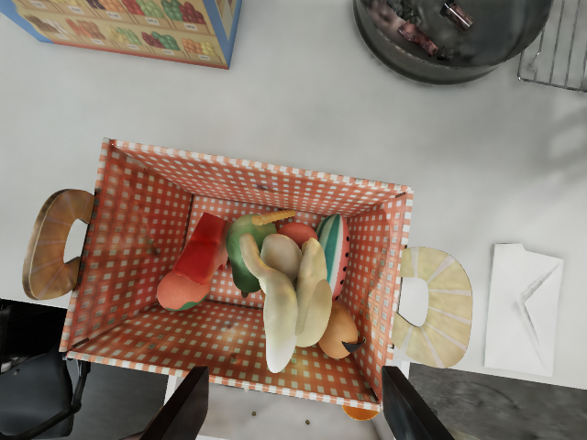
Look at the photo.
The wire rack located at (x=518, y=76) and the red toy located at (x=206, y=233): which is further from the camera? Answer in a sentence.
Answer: I'd go with the wire rack.
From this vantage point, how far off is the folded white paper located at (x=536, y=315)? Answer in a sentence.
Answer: It's about 0.234 m away.
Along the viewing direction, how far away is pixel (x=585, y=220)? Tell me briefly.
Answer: Roughly 0.248 m from the viewpoint.
